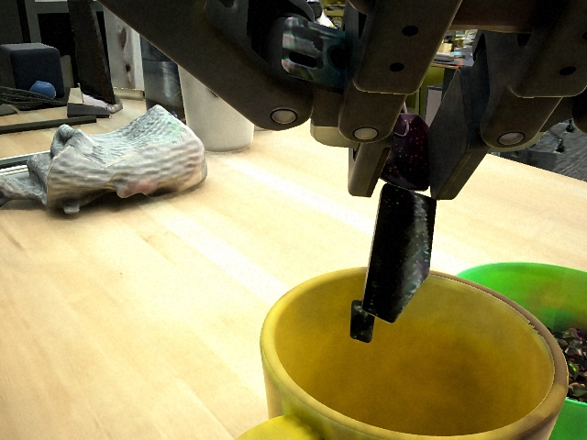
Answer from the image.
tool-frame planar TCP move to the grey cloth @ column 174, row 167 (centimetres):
left 14, up 16
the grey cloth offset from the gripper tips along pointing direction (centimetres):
33
